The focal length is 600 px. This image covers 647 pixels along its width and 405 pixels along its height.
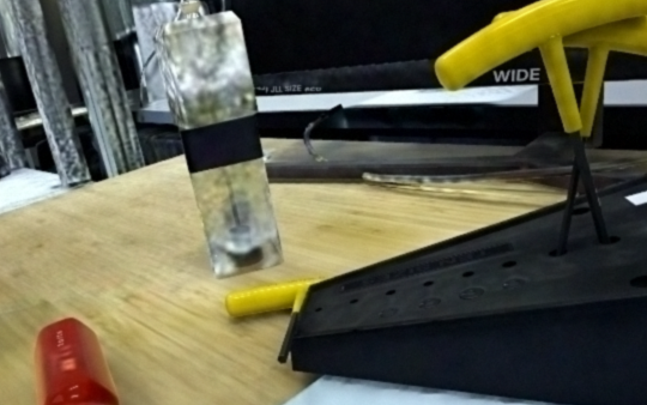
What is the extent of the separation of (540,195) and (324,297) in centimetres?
20.6

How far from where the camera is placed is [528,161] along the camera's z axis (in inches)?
17.66

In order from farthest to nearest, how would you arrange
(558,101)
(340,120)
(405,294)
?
(340,120)
(405,294)
(558,101)

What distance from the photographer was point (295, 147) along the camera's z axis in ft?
2.335

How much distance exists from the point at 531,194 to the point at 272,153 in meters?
0.348

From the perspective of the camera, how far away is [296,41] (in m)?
0.599

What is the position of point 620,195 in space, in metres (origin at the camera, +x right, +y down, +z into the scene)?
(0.131, -0.003, 0.279)

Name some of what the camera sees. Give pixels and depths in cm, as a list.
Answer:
- tall rectangular block (212, 104): 33.5 cm

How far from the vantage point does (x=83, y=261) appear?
0.440 metres

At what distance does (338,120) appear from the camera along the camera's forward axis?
4.014ft

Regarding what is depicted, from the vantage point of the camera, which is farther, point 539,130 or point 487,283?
point 539,130

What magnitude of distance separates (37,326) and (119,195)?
0.305m

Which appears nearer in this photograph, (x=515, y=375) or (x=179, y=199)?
(x=515, y=375)

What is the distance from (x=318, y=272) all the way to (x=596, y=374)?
179mm

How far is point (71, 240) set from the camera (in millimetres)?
500

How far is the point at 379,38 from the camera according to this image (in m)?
0.519

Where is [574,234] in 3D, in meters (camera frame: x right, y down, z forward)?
(0.103, 0.013, 0.256)

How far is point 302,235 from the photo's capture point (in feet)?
1.370
